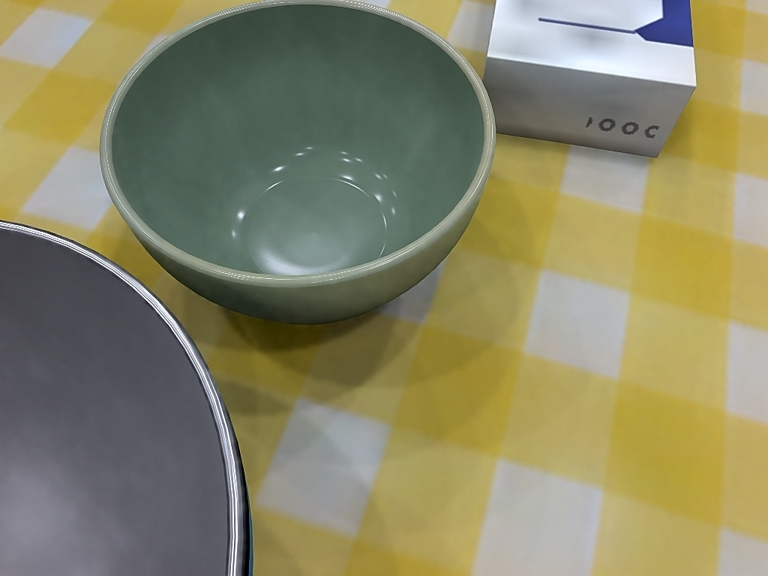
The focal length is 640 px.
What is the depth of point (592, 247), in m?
0.197
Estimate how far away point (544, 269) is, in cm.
19.2
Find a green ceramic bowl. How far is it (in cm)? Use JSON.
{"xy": [304, 163], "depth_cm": 20.3}
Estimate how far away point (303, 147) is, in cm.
20.3
